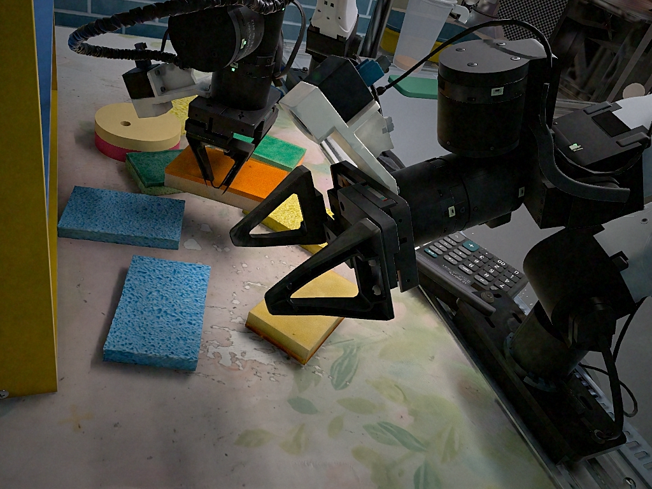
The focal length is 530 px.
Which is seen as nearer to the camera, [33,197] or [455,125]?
[33,197]

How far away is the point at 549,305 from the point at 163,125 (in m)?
0.518

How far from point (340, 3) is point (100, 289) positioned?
20.62 inches

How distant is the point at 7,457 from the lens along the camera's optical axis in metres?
0.361

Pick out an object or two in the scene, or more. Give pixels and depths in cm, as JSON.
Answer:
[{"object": "blue cleaning sponge", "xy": [138, 330], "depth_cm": 45.2}]

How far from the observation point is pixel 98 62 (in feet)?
2.860

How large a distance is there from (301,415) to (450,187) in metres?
0.229

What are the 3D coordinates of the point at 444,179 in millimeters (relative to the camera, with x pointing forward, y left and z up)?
(363, -81, 45)

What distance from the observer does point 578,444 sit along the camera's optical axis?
0.467m

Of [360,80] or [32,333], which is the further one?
[32,333]

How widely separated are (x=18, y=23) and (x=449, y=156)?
0.272 m

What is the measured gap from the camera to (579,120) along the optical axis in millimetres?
392

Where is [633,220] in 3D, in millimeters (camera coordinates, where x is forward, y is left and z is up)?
(442, -258, 20)

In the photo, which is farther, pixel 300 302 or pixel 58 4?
pixel 58 4

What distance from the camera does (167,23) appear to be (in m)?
1.076

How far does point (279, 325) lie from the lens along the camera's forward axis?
1.615ft

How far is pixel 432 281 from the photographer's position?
2.017 ft

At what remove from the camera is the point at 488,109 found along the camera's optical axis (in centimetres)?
32.9
